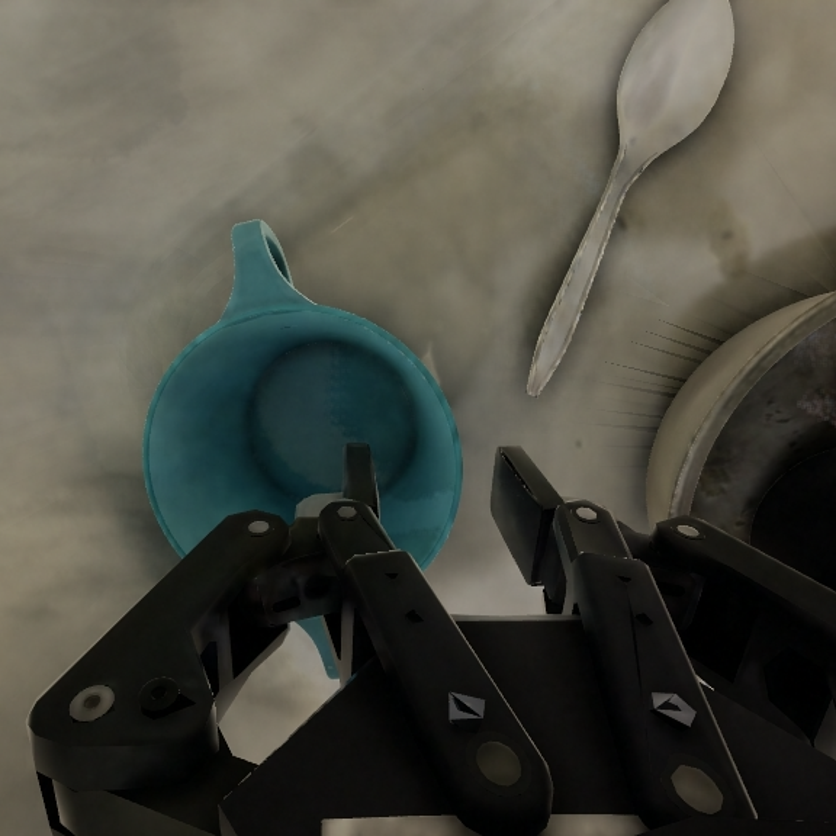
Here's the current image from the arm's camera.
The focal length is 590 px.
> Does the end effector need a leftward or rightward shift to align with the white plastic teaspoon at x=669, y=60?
Right.
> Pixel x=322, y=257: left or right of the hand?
Left.
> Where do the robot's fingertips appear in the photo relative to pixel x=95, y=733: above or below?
Above.
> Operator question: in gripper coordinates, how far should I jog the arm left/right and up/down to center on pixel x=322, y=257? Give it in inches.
1.2 in left, 2.1 in up.
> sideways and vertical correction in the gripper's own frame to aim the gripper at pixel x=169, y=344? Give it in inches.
3.7 in left, 0.8 in up.
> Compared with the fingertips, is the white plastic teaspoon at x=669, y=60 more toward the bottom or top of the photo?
Top.
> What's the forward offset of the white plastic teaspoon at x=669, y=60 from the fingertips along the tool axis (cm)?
Approx. 5.8 cm.
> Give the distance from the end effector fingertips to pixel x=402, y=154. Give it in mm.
Approx. 118 mm.
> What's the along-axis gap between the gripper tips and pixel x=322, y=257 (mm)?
Approx. 79 mm.
